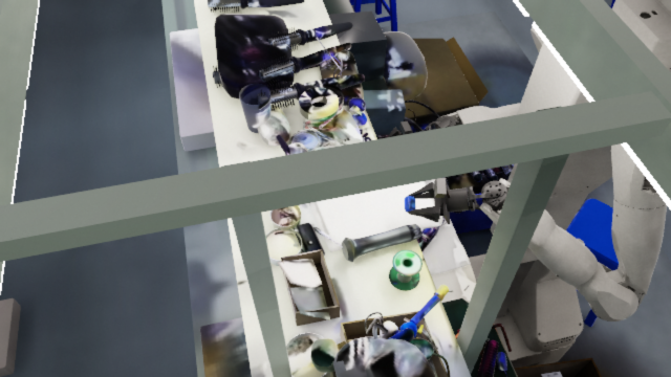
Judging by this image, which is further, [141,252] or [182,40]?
[141,252]

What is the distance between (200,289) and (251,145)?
55.9cm

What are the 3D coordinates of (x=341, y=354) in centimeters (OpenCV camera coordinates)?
(1.2, 35.6, 119.7)

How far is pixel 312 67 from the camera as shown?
195.3 centimetres

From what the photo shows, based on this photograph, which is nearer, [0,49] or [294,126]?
[0,49]

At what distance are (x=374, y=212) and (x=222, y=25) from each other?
88.1 cm

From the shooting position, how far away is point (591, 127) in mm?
699

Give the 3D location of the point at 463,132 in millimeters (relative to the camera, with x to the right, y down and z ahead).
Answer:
(159, -69, 692)

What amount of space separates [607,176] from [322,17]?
116.4cm

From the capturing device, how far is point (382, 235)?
4.827 ft

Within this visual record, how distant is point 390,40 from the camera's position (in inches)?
114.83

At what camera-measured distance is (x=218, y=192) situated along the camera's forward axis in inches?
24.84

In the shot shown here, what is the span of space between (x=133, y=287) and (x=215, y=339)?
1.115 meters

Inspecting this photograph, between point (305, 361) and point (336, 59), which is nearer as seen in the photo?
point (305, 361)

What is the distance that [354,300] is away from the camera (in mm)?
1409

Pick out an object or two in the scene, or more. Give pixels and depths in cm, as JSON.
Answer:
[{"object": "small carton", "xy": [314, 285], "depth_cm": 136.8}, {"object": "folded white sheet", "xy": [447, 248], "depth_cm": 202.9}, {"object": "dark grey cylinder", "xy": [363, 245], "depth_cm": 144.7}, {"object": "round brush", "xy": [299, 37], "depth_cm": 197.1}]

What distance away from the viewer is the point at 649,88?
0.812 metres

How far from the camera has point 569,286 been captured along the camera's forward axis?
227.2cm
